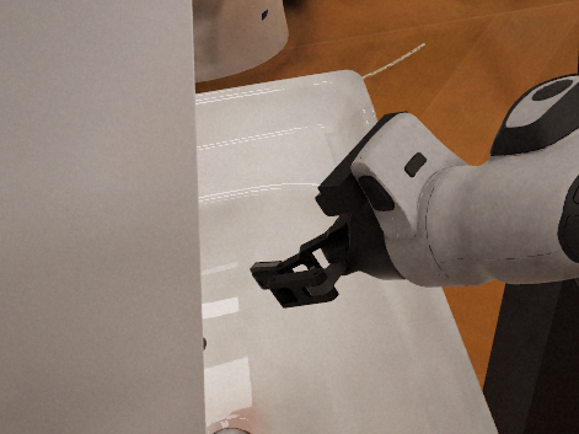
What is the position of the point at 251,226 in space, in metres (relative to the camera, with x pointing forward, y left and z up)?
(1.935, 0.046, -0.012)

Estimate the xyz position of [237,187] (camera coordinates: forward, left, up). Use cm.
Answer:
(192.5, 6.2, 3.5)

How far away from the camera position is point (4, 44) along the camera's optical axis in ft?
2.089

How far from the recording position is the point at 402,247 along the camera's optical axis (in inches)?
45.86

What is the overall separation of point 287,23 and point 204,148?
4.076ft

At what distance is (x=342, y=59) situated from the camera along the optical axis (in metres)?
3.107

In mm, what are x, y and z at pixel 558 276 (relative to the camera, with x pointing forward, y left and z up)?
(1085, -182, -40)

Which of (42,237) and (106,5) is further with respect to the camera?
(42,237)

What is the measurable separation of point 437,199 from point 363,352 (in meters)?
0.723

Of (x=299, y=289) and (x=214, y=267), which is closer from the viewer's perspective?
(x=299, y=289)

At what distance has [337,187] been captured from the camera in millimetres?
1158

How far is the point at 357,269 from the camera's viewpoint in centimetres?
123.0

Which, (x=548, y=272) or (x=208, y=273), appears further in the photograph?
(x=208, y=273)

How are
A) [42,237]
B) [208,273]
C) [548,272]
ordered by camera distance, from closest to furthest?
1. [42,237]
2. [548,272]
3. [208,273]

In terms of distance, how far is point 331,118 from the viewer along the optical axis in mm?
1983

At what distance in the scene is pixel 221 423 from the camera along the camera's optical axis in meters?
1.870

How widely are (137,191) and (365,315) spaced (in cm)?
114.6

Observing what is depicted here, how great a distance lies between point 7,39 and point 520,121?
1.879 ft

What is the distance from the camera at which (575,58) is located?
312.3 cm

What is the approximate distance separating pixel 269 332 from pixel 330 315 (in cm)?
8.0

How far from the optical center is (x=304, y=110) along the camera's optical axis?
6.501 ft

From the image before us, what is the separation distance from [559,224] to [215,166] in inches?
36.56

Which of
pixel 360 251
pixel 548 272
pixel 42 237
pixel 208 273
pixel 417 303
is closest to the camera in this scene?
pixel 42 237
